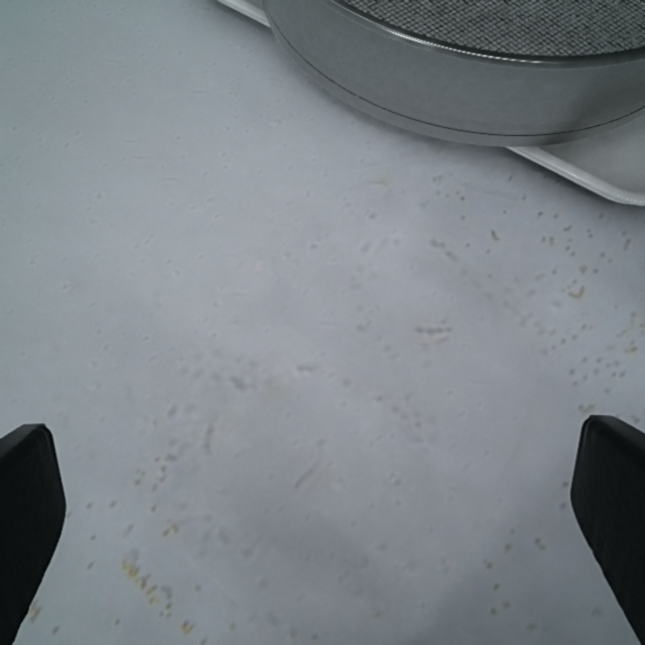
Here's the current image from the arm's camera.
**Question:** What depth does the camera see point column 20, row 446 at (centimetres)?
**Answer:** 11.2 centimetres

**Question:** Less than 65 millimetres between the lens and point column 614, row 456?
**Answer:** No

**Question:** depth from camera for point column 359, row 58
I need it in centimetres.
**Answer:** 23.3 centimetres

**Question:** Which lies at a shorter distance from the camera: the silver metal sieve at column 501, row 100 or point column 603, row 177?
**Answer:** The silver metal sieve at column 501, row 100

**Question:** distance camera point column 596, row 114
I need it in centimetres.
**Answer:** 23.8 centimetres

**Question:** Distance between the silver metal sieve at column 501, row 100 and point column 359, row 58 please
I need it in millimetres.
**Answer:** 52 millimetres

